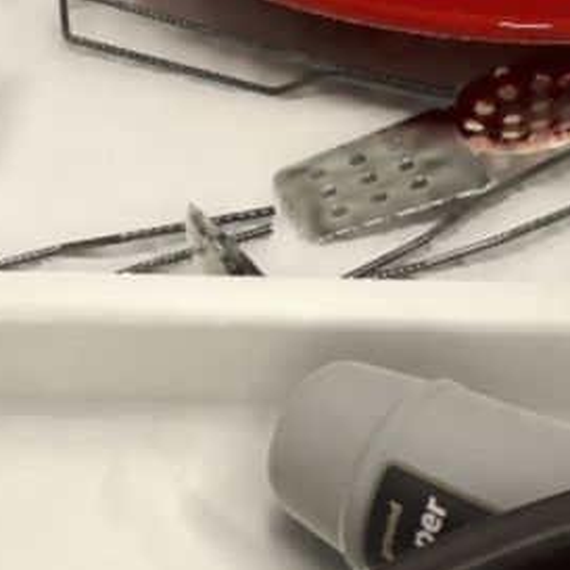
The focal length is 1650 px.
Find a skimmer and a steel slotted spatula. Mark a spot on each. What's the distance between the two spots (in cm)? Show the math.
Skimmer: at (535, 69), depth ≈ 40.6 cm
Steel slotted spatula: at (443, 138), depth ≈ 37.9 cm
Offset across the image ≈ 3.2 cm
Depth offset = 40.6 - 37.9 = 2.7 cm
Straight-line distance = √(offset across the image² + depth offset²) = √(3.2² + 2.7²) = 4.2 cm
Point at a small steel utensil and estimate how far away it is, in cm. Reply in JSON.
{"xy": [362, 272], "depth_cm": 35.3}
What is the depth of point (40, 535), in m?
0.30
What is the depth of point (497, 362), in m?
0.31
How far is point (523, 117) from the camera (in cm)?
39.6
